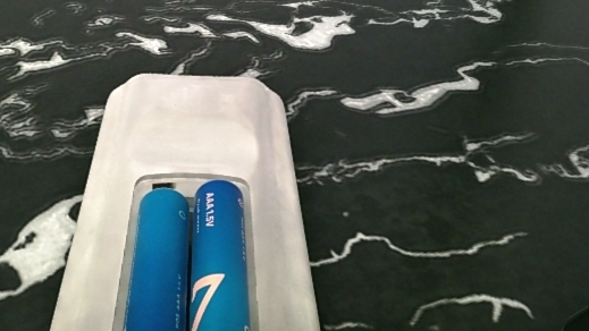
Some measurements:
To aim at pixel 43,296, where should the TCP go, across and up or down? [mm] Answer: 47 millimeters left and 26 millimeters down
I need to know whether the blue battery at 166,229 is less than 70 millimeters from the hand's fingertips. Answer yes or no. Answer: yes
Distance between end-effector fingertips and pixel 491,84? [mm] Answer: 159 millimeters
